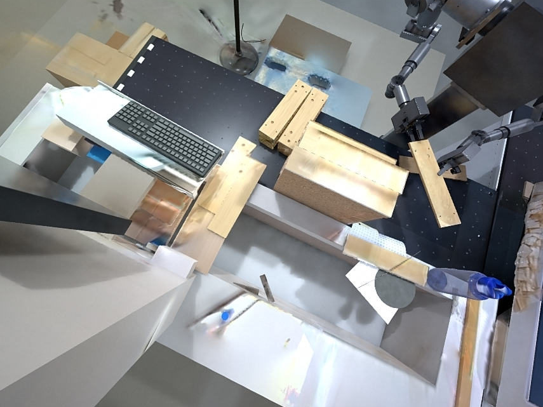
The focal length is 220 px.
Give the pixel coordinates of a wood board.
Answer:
(438, 194)

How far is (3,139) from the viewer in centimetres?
86.7

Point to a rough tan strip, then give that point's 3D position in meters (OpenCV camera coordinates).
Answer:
(538, 218), at (1.159, 0.062, 1.063)

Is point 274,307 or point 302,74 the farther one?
point 302,74

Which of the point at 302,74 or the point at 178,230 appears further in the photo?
the point at 302,74

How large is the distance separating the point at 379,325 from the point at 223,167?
1.25 meters

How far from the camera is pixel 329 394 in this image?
2.880 feet

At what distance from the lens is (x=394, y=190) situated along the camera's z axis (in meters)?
0.77

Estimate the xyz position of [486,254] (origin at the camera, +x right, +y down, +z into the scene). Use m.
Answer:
(1.094, 0.256, 1.226)

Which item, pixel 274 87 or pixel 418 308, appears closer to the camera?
pixel 418 308

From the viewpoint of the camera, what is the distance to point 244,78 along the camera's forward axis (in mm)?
1235

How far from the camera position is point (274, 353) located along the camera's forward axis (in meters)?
0.88

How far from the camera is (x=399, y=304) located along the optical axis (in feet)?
3.24

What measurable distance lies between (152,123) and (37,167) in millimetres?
812

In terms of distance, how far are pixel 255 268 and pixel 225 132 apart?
79.3 centimetres

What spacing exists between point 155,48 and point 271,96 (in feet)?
2.42

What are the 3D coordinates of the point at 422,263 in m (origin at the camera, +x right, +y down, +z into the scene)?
(0.654, 0.262, 1.028)

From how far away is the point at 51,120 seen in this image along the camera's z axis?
0.92 metres

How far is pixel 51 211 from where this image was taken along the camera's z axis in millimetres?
284
